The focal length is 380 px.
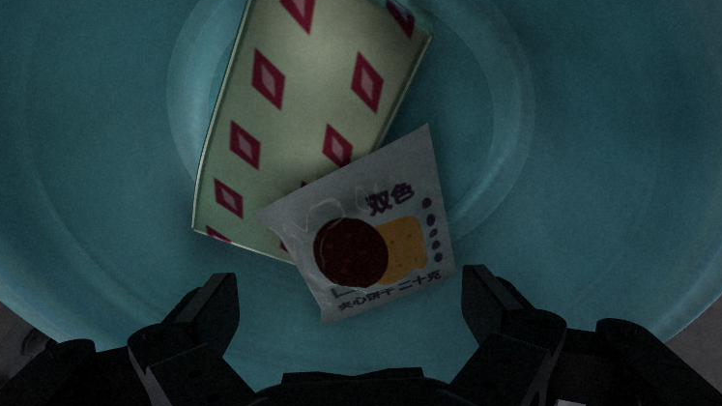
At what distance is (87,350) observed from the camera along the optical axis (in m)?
0.092

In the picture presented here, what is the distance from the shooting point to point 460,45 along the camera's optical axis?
0.518 feet

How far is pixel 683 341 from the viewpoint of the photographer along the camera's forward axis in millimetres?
215

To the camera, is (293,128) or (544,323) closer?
(544,323)

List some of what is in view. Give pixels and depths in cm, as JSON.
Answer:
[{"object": "white snack packet", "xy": [378, 242], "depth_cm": 18.1}]

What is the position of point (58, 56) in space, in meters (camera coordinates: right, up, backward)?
(-0.087, 0.042, -0.111)

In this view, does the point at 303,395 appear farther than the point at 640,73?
No

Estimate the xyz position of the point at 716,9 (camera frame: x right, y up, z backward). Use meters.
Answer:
(0.064, 0.035, -0.068)

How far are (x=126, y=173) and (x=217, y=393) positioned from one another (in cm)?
13.1

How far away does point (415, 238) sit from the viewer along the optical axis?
184mm

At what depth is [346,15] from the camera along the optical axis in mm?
127

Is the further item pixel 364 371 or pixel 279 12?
pixel 364 371

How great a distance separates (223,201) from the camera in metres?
0.183

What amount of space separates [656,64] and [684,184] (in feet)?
0.125

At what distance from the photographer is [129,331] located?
0.169m

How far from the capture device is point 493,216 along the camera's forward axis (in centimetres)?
20.8

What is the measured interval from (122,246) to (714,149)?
208mm

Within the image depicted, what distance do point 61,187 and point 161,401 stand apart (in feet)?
0.346
